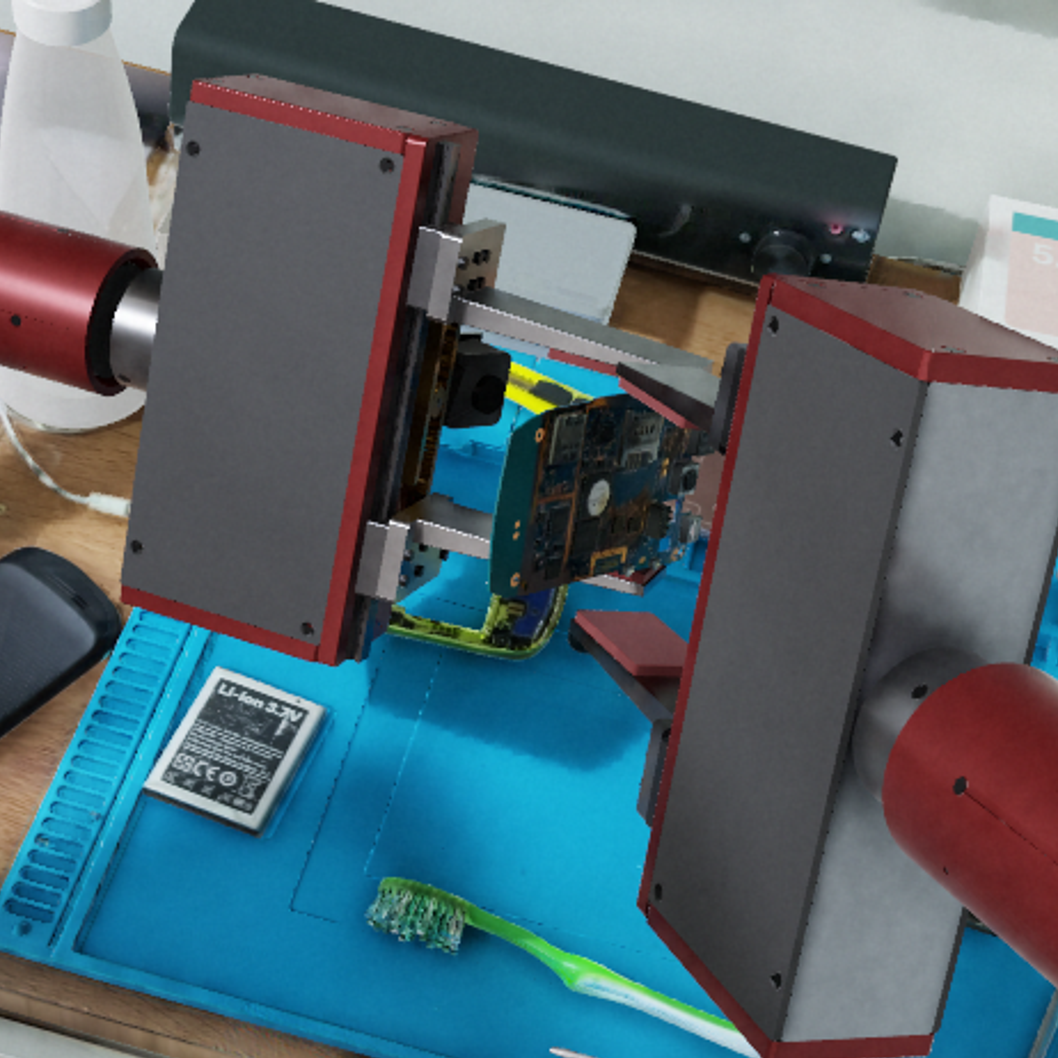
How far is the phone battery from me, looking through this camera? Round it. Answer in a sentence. The depth of the phone battery is 76 centimetres.
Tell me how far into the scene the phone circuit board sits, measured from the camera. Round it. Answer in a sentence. Measured from the camera, the phone circuit board is 61 centimetres away.
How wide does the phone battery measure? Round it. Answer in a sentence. The phone battery is approximately 4 centimetres in width.
